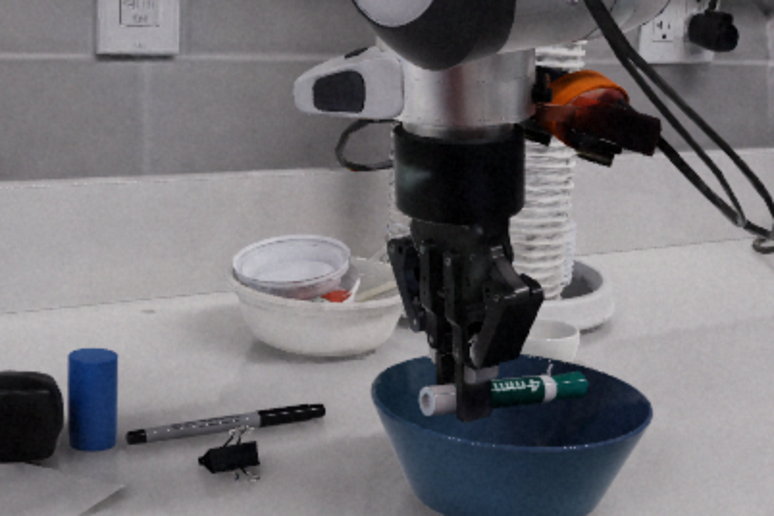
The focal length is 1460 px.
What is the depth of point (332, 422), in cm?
101.8
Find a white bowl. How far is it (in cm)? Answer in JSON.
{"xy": [295, 318], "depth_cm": 111.3}
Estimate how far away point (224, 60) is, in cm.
125.2
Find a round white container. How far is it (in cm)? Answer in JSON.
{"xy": [282, 270], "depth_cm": 118.8}
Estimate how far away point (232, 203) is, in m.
1.274
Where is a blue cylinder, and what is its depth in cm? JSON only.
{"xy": [85, 382], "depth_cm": 90.7}
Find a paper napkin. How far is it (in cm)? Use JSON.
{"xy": [4, 499], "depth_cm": 83.9}
